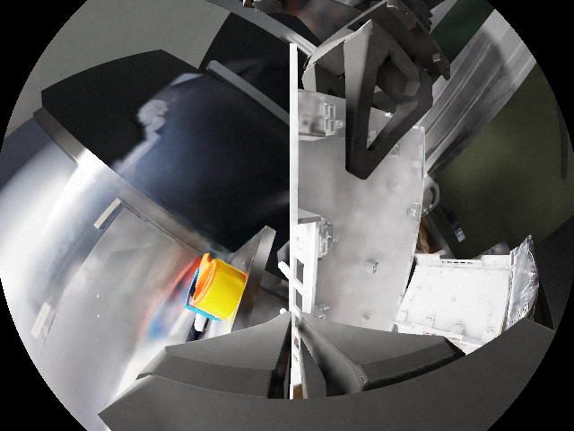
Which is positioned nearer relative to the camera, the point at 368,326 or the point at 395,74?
the point at 395,74

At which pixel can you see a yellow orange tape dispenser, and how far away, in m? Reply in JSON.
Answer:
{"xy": [219, 288], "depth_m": 0.261}

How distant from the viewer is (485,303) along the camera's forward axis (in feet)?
0.68

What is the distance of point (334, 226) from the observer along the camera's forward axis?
0.12m

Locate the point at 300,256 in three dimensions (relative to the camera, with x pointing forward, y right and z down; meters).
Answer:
(0.084, 0.006, 0.017)

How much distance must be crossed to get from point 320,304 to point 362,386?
12.5 centimetres

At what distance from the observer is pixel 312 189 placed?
0.11 metres

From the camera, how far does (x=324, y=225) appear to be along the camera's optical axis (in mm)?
103

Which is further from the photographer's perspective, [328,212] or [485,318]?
[485,318]

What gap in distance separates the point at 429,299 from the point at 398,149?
1.167 feet

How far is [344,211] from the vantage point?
0.12 m

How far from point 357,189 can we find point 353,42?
0.291 ft

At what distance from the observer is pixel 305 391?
54 mm

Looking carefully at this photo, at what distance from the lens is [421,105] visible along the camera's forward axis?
0.09 metres

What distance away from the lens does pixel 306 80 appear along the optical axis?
122mm

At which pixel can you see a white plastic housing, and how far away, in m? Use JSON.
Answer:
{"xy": [473, 294], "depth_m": 0.240}

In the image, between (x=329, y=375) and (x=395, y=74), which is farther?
(x=395, y=74)

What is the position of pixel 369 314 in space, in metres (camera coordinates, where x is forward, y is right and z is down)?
(0.163, 0.078, 0.093)

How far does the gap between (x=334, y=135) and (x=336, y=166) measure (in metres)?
0.02
